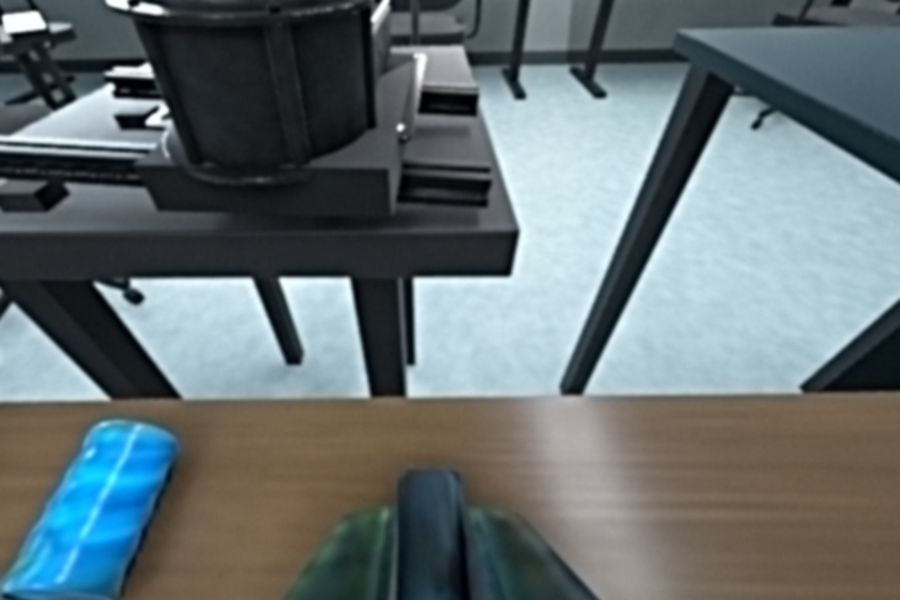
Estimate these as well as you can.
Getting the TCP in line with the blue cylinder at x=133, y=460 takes 0.074 metres left and 0.015 metres up.
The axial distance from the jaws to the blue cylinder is 0.012 metres.
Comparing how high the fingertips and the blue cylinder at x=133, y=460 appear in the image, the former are lower.
